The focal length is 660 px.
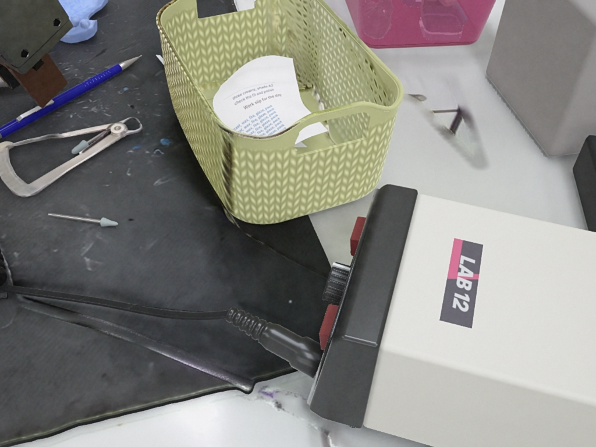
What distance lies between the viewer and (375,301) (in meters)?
0.292

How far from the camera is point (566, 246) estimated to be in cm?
32.0

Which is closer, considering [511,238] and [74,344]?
[511,238]

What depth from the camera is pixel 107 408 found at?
339mm

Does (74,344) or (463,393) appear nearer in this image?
(463,393)

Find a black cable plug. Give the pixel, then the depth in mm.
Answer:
(308, 352), 326 mm

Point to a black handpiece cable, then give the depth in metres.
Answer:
(82, 298), 0.370 metres

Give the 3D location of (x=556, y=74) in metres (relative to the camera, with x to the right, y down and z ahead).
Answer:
(0.182, -0.105, 0.466)

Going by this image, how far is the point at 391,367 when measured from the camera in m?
0.285

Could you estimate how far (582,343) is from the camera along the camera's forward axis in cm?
28.1

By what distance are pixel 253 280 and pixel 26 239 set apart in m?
0.147

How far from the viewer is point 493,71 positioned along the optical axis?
0.550 m

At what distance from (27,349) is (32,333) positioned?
0.035ft

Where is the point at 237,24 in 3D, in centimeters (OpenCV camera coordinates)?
(-4.6, -15.0, 49.8)

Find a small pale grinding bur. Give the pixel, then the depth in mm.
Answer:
(103, 222), 422 mm

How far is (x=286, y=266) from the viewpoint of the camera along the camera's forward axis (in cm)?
40.8

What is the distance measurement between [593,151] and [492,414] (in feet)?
0.777

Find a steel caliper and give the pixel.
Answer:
[33,188]

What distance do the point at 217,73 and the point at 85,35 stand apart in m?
0.136

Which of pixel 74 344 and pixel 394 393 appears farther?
pixel 74 344

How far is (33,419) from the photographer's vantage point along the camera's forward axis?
333 mm
